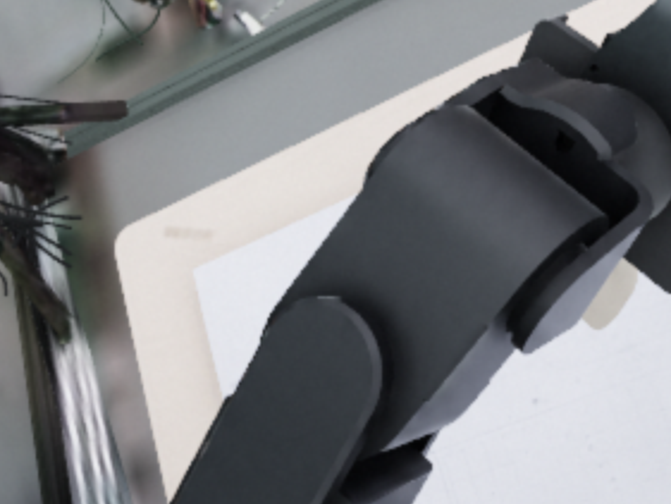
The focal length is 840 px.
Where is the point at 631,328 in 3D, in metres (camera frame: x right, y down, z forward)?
(0.256, 0.065, 0.725)

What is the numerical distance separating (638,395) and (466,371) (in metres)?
0.513

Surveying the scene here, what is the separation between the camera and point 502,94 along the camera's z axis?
0.920ft

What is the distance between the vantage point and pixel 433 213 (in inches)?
9.71

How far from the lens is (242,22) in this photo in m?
1.707

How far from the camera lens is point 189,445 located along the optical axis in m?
0.908

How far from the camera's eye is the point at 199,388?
91.4cm

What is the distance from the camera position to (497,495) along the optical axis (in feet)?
2.463

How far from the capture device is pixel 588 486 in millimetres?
721

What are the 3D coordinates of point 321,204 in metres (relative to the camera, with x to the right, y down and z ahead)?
(-0.015, -0.052, 0.890)

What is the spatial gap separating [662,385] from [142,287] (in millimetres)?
561

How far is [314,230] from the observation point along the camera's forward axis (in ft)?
2.844

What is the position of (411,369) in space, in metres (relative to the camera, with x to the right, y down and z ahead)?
(0.023, 0.034, 0.249)

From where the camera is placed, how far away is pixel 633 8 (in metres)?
0.785

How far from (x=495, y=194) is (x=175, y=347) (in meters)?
0.737
